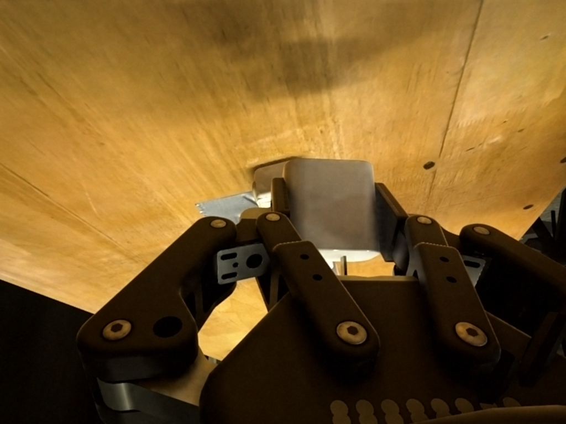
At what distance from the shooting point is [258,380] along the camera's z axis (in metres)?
0.064

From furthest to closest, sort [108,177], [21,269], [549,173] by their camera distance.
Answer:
1. [21,269]
2. [549,173]
3. [108,177]

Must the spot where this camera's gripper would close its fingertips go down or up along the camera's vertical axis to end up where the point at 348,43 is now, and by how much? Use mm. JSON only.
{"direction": "up", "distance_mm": 86}

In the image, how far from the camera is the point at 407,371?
6.8 cm

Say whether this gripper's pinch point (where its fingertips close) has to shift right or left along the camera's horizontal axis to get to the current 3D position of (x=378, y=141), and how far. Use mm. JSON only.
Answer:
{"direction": "right", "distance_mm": 52}

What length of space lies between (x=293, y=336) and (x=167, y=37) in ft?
0.532

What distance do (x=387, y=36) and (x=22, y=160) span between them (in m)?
0.244

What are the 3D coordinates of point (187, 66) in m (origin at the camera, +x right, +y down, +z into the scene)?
(-0.053, -0.080, 0.184)

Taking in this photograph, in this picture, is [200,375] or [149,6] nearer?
[200,375]

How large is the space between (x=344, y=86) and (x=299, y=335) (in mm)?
174

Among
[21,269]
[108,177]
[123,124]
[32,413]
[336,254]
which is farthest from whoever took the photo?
[32,413]

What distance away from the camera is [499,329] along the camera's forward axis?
0.079 meters

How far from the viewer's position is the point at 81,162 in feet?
0.762

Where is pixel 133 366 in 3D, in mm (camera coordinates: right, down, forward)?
(-30, 31, 67)

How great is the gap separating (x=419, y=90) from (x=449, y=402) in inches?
7.93

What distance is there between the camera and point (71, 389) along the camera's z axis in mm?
484

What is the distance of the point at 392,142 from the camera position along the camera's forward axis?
0.255m

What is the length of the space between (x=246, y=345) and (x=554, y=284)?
8.7 centimetres

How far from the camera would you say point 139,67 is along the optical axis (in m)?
0.181

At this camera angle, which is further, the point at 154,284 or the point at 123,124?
the point at 123,124

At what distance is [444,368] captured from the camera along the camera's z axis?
0.226ft

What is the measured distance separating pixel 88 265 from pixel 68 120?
0.678 ft

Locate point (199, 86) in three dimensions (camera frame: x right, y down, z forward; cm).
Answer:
(-4.9, -7.3, 19.5)

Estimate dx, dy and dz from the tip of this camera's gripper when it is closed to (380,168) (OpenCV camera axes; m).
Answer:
(0.061, -0.030, 0.115)

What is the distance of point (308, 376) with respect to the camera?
0.214ft

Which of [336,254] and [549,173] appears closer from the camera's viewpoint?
[336,254]

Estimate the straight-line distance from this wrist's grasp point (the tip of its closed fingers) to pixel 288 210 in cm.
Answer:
4.3
